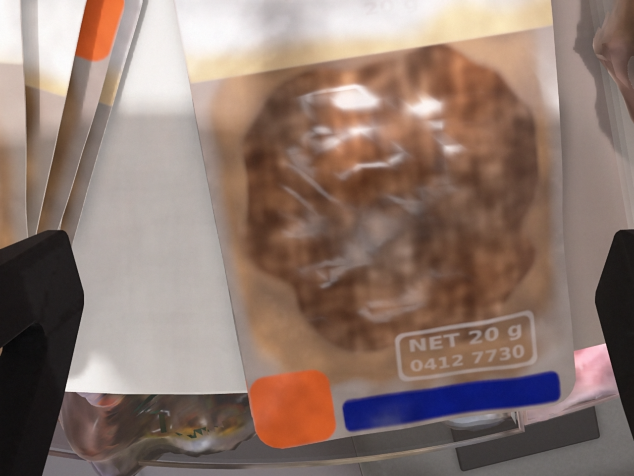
> Need depth of the surface at (56, 170) from the camera. Tell me briefly.
Close to 145 mm.
> How far into the scene is the surface at (73, 225), counting from the camera? Tell me briefly.
Depth: 163 mm.
> How far away does the surface at (290, 176) sit from the point where this was shot? Tell me briefly.
Looks like 142 mm.
> i need the depth for the surface at (46, 175)
Tell me briefly.
Approximately 128 mm.
> How far do you reckon the surface at (73, 225) is from the surface at (46, 175)? Tell me briefly.
Best guess: 37 mm.
> Please compute the straight-line distance between the surface at (343, 38) and the surface at (290, 176). Tell me briefly.
Estimated: 32 mm.
